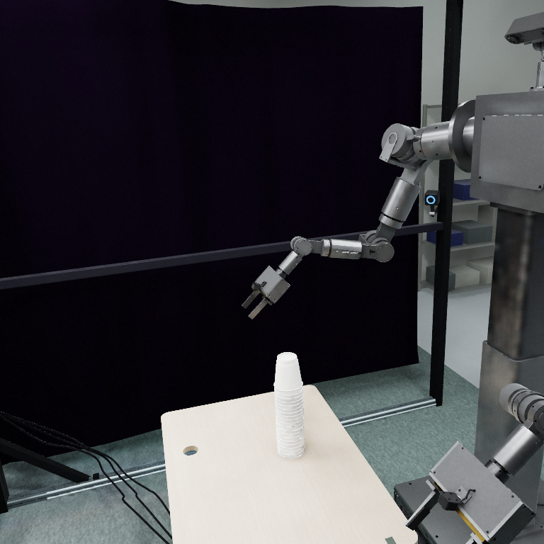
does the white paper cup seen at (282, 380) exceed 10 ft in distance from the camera No
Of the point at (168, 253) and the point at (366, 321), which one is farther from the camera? point at (366, 321)
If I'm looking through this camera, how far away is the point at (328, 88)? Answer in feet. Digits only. 8.9
